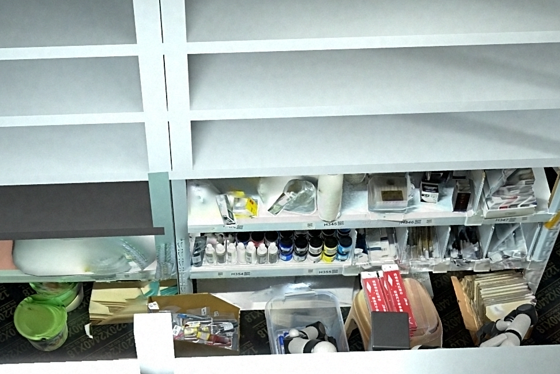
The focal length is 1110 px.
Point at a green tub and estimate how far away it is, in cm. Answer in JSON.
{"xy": [31, 318], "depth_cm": 457.1}
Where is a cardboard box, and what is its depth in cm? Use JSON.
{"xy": [210, 300], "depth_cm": 456.3}
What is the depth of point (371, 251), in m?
4.48
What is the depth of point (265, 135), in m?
4.05
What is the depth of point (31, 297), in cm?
462.0
